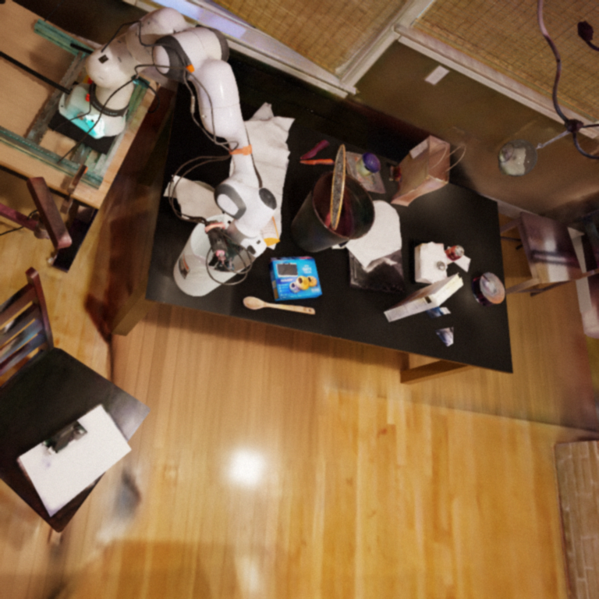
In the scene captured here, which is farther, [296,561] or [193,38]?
[296,561]

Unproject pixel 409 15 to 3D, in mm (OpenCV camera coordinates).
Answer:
(509, -1308, 2519)

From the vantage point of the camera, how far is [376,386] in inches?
123.36

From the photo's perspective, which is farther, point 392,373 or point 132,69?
point 392,373

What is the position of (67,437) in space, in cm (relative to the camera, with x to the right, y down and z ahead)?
(-79.5, 47.2, 187.1)

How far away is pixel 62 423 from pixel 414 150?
5.948 ft

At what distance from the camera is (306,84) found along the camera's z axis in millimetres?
2981

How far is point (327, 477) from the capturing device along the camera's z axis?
282.1 cm

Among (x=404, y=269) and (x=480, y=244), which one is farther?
(x=480, y=244)

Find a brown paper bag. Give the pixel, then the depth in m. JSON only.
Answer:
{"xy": [434, 157], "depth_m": 2.513}

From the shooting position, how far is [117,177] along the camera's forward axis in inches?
108.17

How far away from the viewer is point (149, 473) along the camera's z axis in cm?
241.4

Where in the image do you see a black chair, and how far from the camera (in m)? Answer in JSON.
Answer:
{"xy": [26, 420], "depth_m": 1.848}

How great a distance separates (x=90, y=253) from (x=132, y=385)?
652mm

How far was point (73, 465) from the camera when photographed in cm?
187.5

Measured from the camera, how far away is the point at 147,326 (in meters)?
2.599

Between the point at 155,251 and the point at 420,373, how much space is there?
1.761 metres

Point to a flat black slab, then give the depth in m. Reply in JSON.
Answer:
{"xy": [396, 256], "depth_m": 2.431}

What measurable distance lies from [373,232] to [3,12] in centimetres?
159.7

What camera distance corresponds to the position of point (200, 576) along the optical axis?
239.0cm
